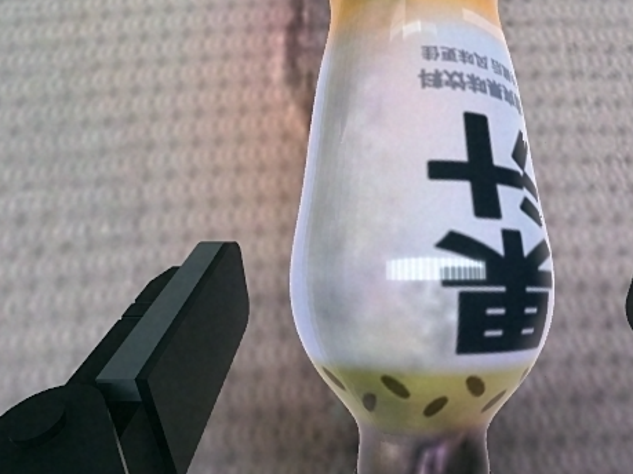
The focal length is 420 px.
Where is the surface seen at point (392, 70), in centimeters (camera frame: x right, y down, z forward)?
(1.7, -3.6, 8.7)

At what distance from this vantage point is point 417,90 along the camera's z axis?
8.4 centimetres

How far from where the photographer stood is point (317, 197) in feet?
0.306

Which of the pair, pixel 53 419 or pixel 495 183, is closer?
pixel 53 419

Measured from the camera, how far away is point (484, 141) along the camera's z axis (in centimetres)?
8.2

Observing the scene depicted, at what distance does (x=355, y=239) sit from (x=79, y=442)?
0.161 ft

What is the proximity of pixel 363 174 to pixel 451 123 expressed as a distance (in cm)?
2.1

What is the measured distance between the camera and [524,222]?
0.081 m

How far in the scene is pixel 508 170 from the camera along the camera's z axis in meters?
0.083

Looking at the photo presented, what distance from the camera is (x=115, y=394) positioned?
62 millimetres

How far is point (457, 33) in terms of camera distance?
3.43 inches

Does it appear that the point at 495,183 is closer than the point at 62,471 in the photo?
No

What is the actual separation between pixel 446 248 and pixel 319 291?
0.089 ft

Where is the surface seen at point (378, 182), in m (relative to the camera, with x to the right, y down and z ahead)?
(0.013, -0.011, 0.082)

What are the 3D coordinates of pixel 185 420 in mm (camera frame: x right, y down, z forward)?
(-19, 27, 72)

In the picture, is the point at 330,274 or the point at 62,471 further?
the point at 330,274

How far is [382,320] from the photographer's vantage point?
78 millimetres

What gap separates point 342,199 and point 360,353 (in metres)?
0.030

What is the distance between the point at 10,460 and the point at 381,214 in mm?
59

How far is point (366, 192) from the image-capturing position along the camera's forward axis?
0.083 metres

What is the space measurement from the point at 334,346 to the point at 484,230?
0.037 metres
